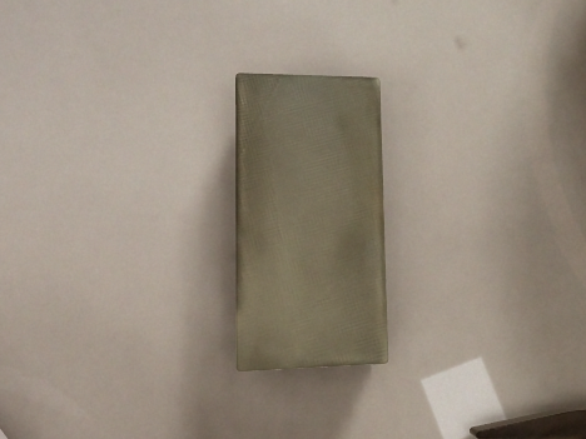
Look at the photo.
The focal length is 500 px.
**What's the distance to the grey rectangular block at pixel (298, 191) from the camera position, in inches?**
7.0

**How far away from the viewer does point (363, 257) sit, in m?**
0.171

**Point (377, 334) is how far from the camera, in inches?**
6.5

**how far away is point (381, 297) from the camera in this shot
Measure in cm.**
16.8

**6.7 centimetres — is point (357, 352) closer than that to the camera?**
no

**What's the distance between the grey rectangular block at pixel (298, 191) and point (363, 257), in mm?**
32

